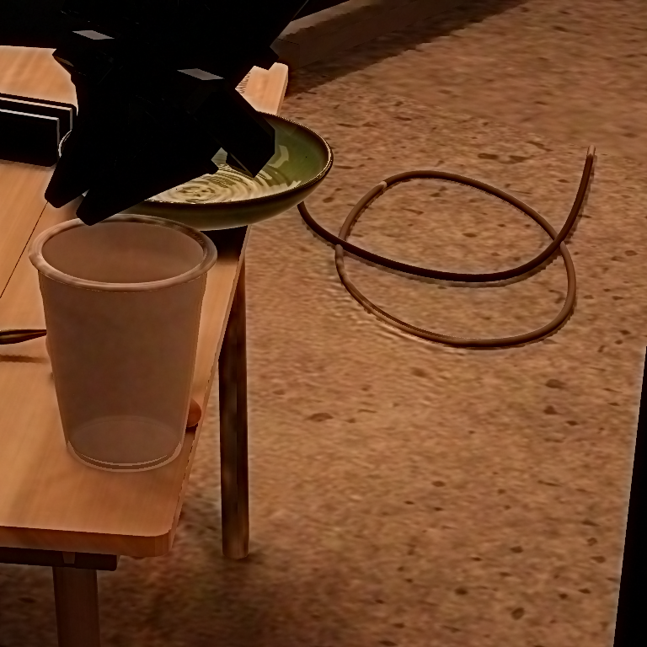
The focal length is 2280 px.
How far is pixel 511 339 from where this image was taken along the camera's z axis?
2493 mm

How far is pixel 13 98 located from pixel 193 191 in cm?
18.5

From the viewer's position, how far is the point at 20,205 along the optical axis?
163.2 centimetres

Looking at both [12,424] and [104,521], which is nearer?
[104,521]

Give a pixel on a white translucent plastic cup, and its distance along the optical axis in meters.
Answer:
[109, 353], 1.237 meters

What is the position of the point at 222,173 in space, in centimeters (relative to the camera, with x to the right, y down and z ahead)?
(-7.4, -11.0, 168.1)

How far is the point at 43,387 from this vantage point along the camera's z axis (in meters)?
1.373

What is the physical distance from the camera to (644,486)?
1.538 m

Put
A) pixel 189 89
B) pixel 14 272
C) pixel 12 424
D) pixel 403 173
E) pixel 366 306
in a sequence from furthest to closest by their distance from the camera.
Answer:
1. pixel 403 173
2. pixel 366 306
3. pixel 14 272
4. pixel 12 424
5. pixel 189 89

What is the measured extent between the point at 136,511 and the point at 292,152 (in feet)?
1.651

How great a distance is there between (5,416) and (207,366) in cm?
13.8

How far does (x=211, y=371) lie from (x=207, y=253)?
162 mm

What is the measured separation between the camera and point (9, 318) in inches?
57.50

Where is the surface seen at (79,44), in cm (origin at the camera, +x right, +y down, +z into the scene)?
(-14.3, -16.4, 133.8)

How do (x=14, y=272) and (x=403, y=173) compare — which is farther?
(x=403, y=173)

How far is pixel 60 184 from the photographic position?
4.278ft

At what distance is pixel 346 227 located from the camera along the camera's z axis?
276.1 centimetres

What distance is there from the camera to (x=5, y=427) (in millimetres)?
1325
